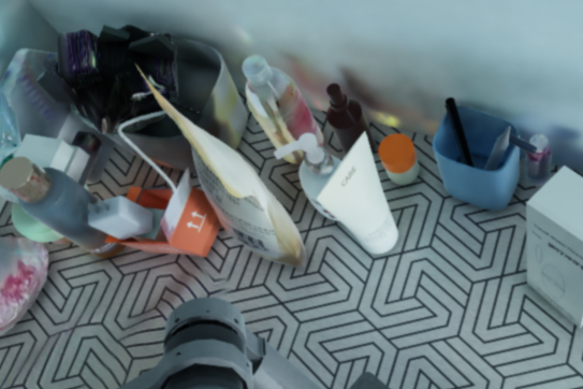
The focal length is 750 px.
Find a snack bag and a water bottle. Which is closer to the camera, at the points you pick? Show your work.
Snack bag: pixel (234, 187), depth ≈ 63.6 cm
Water bottle: pixel (286, 117), depth ≈ 76.3 cm
Compare the depths: 63.6 < 76.3
Closer: snack bag
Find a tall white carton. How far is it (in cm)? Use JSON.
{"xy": [563, 248], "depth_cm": 59.3}
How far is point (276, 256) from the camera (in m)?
0.779
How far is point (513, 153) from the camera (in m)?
0.715
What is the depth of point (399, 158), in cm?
77.8
